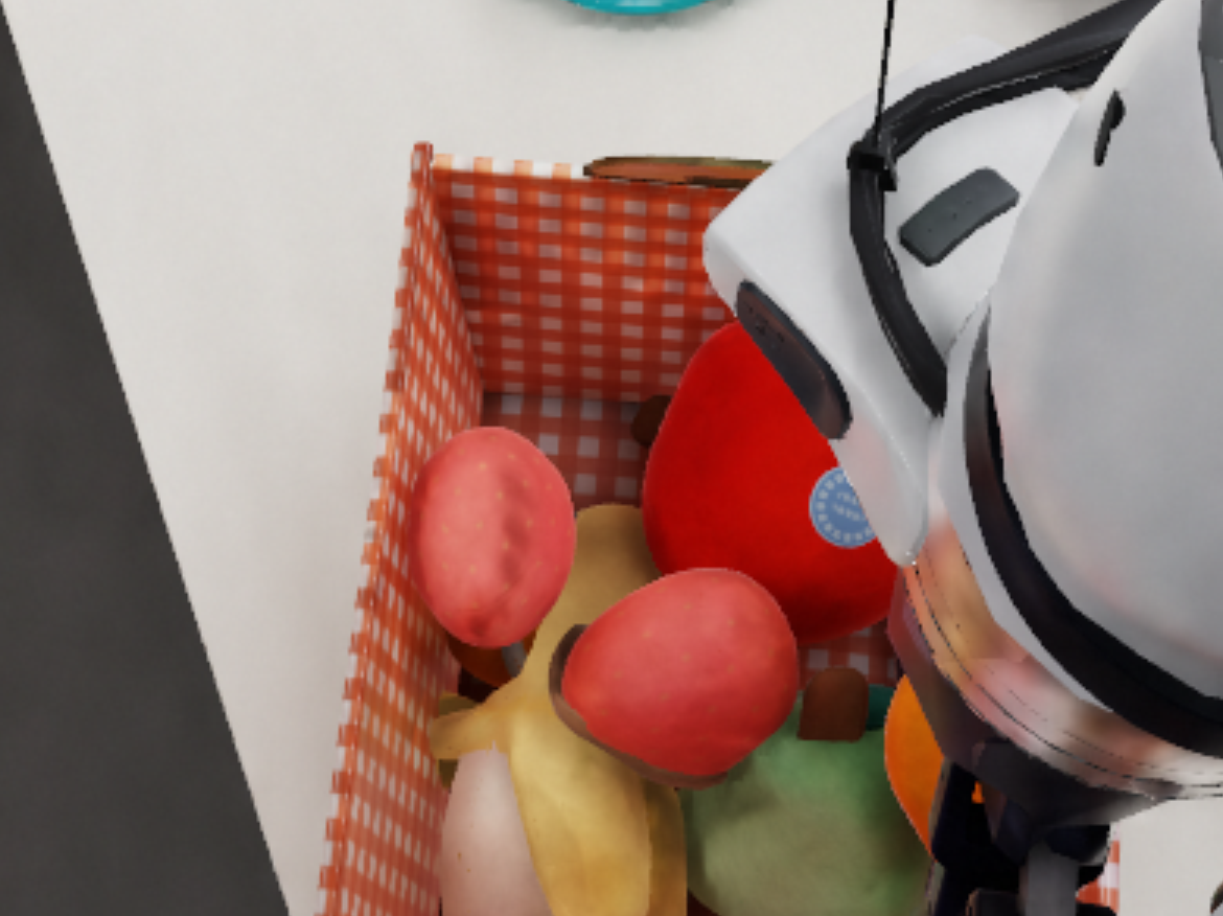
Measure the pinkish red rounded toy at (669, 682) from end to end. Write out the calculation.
Real size ≈ 5.6 cm
Edge pixels: (603, 749), (765, 588)
Size in the image = sqrt((765 - 603)^2 + (749 - 588)^2) = 228 px
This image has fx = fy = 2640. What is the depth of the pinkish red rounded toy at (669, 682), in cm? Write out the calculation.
Depth = focal length * real size / size in the image = 2640 * 5.6 / 228 = 64.8 cm
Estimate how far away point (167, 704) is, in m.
1.463
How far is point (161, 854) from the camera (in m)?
1.433
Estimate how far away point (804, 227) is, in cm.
43.5
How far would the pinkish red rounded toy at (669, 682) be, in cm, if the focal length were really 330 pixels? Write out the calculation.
Depth = focal length * real size / size in the image = 330 * 5.6 / 228 = 8.1 cm
